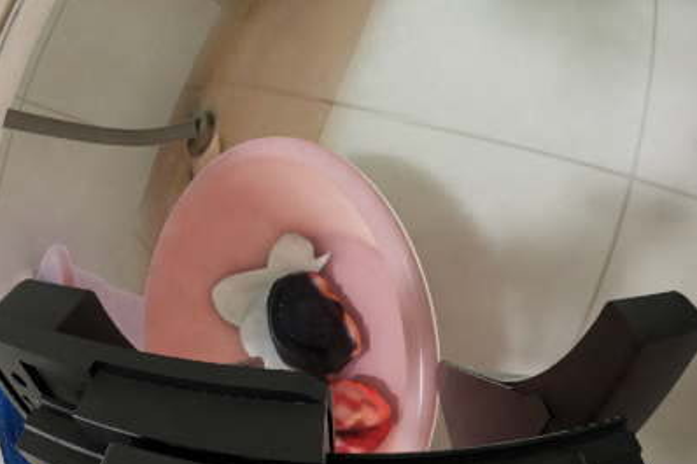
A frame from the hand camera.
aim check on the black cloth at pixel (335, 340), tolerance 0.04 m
no
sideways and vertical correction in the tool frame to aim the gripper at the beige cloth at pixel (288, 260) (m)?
0.062 to the left, then 0.068 down
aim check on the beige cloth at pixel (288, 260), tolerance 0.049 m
no
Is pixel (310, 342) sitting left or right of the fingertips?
left
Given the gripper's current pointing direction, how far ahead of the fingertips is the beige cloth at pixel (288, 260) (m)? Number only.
0.185
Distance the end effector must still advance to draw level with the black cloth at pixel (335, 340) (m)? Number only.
0.111
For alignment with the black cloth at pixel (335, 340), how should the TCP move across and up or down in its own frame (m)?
0.015 to the left, then 0.097 down
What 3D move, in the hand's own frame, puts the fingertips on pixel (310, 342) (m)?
0.035 to the left, then 0.099 down, then 0.110 forward
